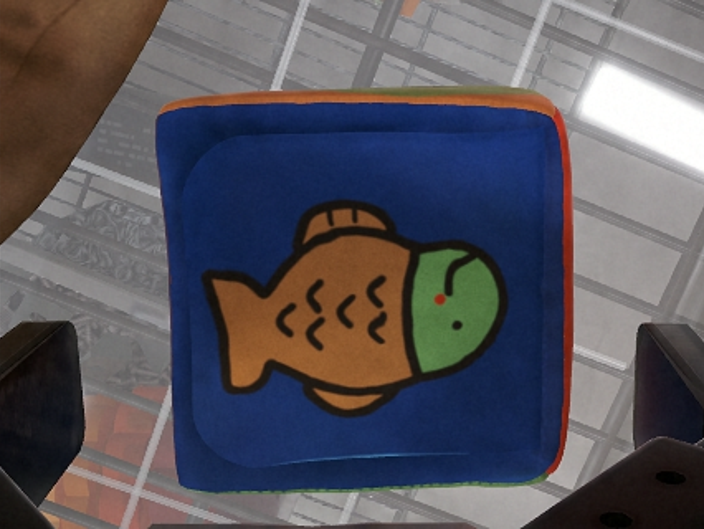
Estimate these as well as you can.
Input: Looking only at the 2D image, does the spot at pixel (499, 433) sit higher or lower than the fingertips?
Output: lower
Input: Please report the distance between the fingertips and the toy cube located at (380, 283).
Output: ~2.0 centimetres
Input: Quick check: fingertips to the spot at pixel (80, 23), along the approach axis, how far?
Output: ~6.5 centimetres
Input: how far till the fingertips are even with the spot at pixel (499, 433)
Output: ~2.0 centimetres
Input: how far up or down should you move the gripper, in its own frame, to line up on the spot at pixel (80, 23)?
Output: 5.3 centimetres up
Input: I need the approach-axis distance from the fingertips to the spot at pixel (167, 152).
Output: ~2.6 centimetres
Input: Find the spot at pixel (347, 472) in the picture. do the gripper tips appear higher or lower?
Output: higher
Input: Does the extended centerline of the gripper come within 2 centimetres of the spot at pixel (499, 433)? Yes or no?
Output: no
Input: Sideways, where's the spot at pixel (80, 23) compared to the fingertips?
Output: 6.5 centimetres to the left
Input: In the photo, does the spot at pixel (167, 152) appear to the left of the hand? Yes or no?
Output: yes
